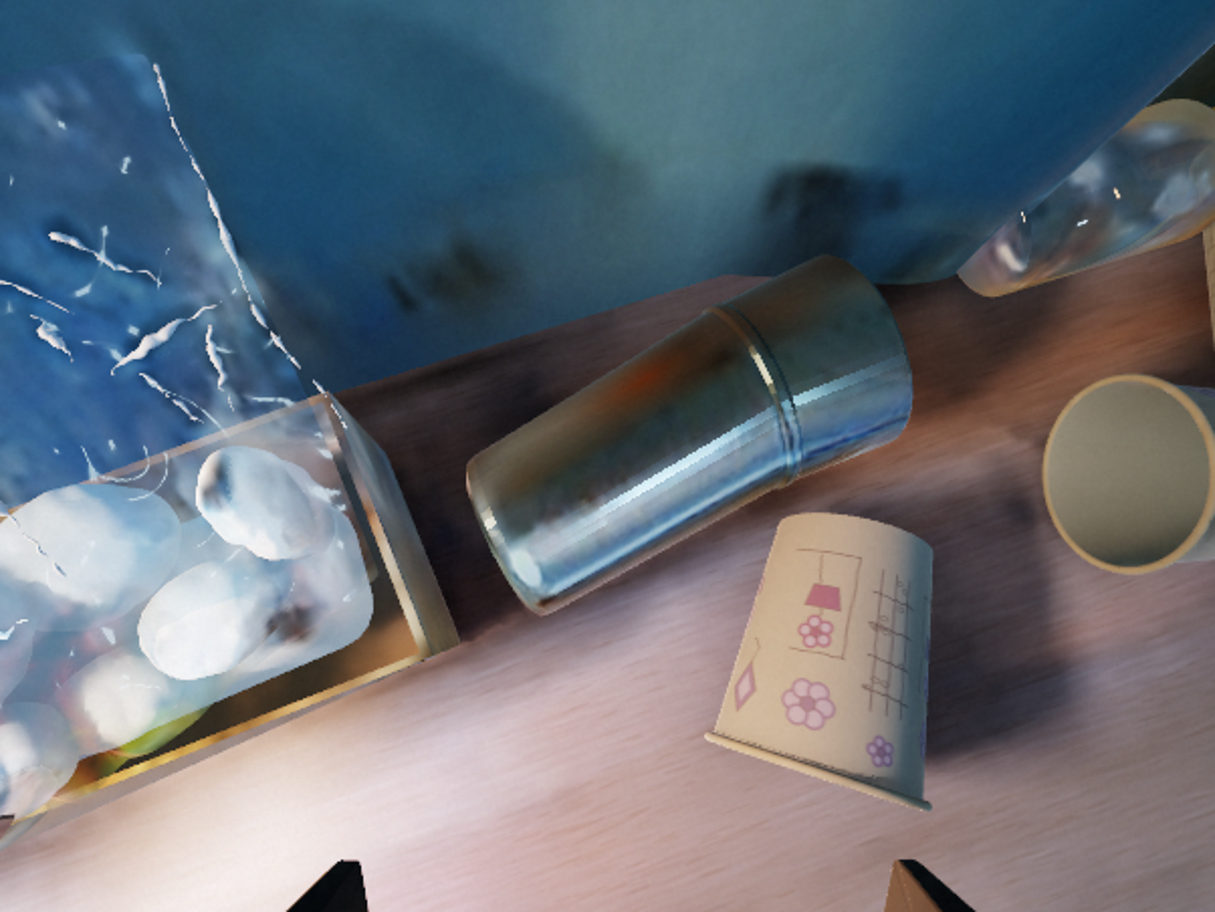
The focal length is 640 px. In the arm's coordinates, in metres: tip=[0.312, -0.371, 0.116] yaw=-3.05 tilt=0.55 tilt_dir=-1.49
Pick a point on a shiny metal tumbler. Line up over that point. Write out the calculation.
Shiny metal tumbler: pixel (765, 374)
Where the gripper would land: (611, 717)
Gap right in the picture ≈ 0.049 m
Gap up in the picture ≈ 0.115 m
Picture right, in the arm's axes = (cos(yaw), sin(yaw)) = (cos(-3.05), sin(-3.05)) = (-0.996, -0.091)
Picture up, in the arm's axes = (-sin(yaw), cos(yaw)) = (0.091, -0.996)
Move = gap right × picture right + gap up × picture up = 0.049 × (-0.996, -0.091) + 0.115 × (0.091, -0.996) = (-0.038, -0.119) m
Target = tip + move = (0.312, -0.371) + (-0.038, -0.119) = (0.274, -0.490) m
Distance to move = √((-0.038)² + (-0.119)²) = 0.125 m
Lined up before moving (within 0.02 m)? 0.125 ≥ 0.02, so no
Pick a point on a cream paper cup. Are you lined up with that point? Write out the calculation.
Cream paper cup: pixel (1195, 459)
Where the gripper would land: (611, 717)
Gap right in the picture ≈ 0.244 m
Gap up in the picture ≈ 0.103 m
Picture right, in the arm's axes = (cos(yaw), sin(yaw)) = (cos(-3.05), sin(-3.05)) = (-0.996, -0.091)
Picture up, in the arm's axes = (-sin(yaw), cos(yaw)) = (0.091, -0.996)
Move = gap right × picture right + gap up × picture up = 0.244 × (-0.996, -0.091) + 0.103 × (0.091, -0.996) = (-0.234, -0.125) m
Target = tip + move = (0.312, -0.371) + (-0.234, -0.125) = (0.078, -0.496) m
Distance to move = √((-0.234)² + (-0.125)²) = 0.265 m
Lined up (within 0.02 m)? 0.265 ≥ 0.02, so no
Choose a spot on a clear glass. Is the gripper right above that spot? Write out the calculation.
Clear glass: pixel (1177, 144)
Where the gripper would land: (611, 717)
Gap right in the picture ≈ 0.210 m
Gap up in the picture ≈ 0.211 m
Picture right, in the arm's axes = (cos(yaw), sin(yaw)) = (cos(-3.05), sin(-3.05)) = (-0.996, -0.091)
Picture up, in the arm's axes = (-sin(yaw), cos(yaw)) = (0.091, -0.996)
Move = gap right × picture right + gap up × picture up = 0.210 × (-0.996, -0.091) + 0.211 × (0.091, -0.996) = (-0.190, -0.229) m
Target = tip + move = (0.312, -0.371) + (-0.190, -0.229) = (0.122, -0.600) m
Distance to move = √((-0.190)² + (-0.229)²) = 0.298 m
Lined up (within 0.02 m)? 0.298 ≥ 0.02, so no
